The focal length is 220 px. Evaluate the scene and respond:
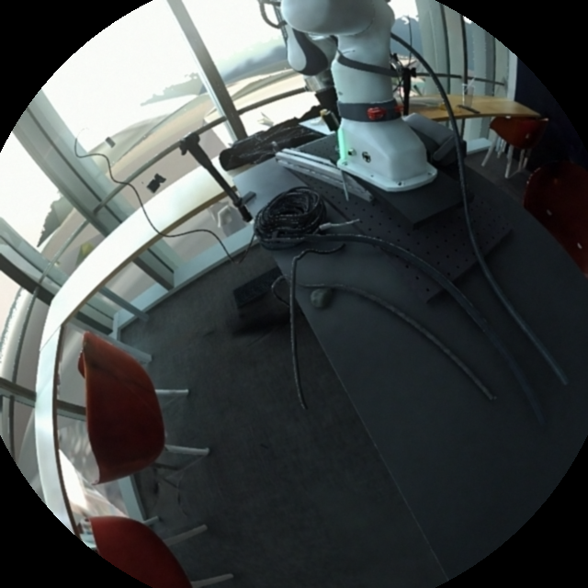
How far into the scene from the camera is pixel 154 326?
5.015 ft

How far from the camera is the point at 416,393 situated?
0.245 metres

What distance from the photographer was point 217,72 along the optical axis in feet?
2.139

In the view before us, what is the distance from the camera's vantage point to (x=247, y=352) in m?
1.217

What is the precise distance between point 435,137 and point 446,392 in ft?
1.837

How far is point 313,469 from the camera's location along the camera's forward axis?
2.688 feet

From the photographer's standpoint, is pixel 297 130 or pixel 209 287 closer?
pixel 297 130

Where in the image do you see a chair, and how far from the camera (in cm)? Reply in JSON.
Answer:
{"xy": [111, 380], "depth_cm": 54.4}

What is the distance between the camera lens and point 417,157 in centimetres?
30.7

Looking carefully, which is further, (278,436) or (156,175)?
(278,436)

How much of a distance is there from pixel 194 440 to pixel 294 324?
1.246m

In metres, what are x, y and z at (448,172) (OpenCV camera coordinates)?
(0.403, -0.317, 0.427)

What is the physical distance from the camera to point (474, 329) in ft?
0.841

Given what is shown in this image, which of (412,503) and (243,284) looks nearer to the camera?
(412,503)

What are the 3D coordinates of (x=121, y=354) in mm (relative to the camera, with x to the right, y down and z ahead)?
(-712, 249, 715)

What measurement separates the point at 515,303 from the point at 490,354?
113 mm

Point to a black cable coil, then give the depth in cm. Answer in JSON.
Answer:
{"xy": [271, 218], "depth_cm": 40.7}

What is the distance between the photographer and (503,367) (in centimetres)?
21.3

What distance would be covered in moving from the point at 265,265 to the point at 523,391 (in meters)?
1.461
